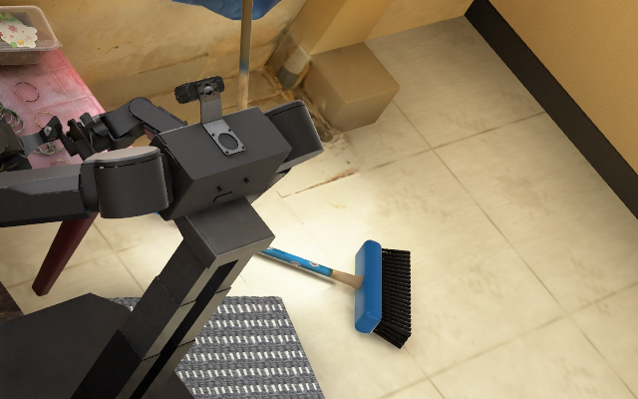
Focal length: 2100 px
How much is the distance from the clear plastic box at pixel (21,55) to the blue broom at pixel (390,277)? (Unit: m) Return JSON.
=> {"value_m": 1.23}
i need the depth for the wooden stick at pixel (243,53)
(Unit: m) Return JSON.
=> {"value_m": 4.89}
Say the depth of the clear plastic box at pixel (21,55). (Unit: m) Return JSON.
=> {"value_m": 4.48}
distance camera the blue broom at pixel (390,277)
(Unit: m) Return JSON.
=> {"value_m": 5.26}
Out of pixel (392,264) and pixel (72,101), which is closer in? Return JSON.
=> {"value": "pixel (72,101)"}
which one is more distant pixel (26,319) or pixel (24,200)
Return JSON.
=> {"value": "pixel (26,319)"}
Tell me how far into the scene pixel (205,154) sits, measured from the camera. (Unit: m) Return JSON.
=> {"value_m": 3.70}
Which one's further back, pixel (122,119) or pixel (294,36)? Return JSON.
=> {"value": "pixel (294,36)"}
